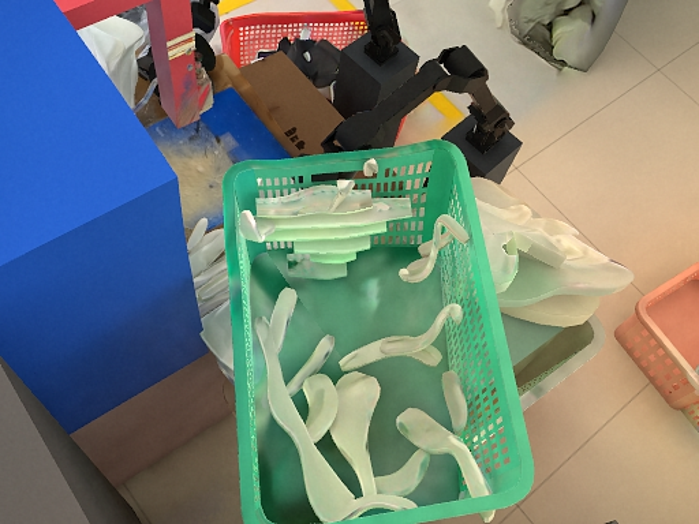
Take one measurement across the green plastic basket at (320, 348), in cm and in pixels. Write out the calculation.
Real span: about 40.1 cm
Edges: (232, 344), (503, 328)
Span in the image = sqrt((503 - 232)^2 + (344 - 328)^2) = 271 px
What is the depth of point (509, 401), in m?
1.057
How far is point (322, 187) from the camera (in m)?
1.283
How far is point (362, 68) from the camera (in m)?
1.826
